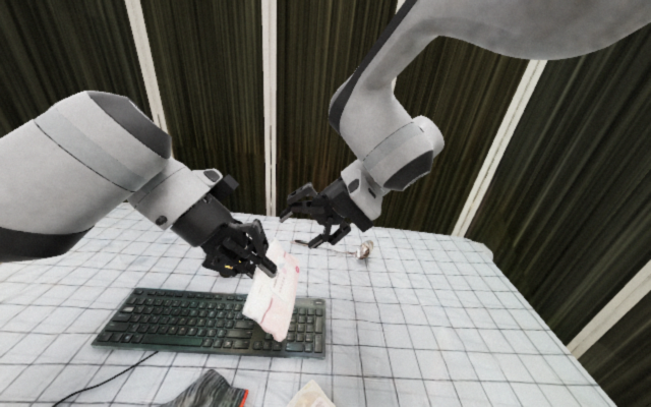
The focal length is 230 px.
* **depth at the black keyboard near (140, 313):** 49.0 centimetres
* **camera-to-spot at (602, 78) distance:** 67.1 centimetres
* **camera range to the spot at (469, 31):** 18.8 centimetres
